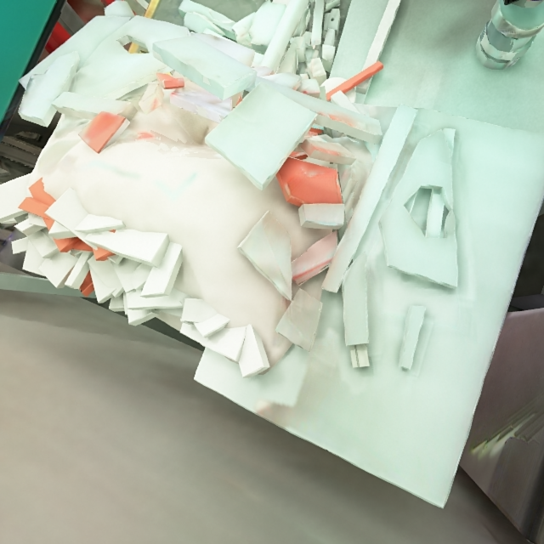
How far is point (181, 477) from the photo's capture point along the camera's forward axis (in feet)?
1.822

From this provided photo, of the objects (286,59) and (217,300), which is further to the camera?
(286,59)

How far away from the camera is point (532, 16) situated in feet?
2.014

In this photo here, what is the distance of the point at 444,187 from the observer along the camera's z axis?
500 mm

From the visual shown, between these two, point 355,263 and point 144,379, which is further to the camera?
point 144,379

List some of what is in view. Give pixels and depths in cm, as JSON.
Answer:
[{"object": "thin salmon-red strip", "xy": [346, 84], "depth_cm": 71.2}, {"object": "rectangular block", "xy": [359, 357], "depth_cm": 50.2}]

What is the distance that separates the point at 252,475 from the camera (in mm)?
644

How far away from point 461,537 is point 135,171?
2.859ft

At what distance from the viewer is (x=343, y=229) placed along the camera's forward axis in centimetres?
55.0

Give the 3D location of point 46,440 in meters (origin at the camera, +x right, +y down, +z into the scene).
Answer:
(-0.303, 0.227, 0.514)

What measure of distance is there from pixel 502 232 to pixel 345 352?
261 mm

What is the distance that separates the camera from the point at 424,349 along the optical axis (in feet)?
1.638

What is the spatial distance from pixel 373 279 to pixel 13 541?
18.96 inches

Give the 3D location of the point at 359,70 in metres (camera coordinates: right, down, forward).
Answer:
(0.172, -0.394, 0.746)

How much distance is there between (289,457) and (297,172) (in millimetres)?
581

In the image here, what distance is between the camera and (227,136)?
1.479 ft

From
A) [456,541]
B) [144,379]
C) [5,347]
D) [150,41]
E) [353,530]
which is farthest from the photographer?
[144,379]

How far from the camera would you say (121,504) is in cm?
44.9
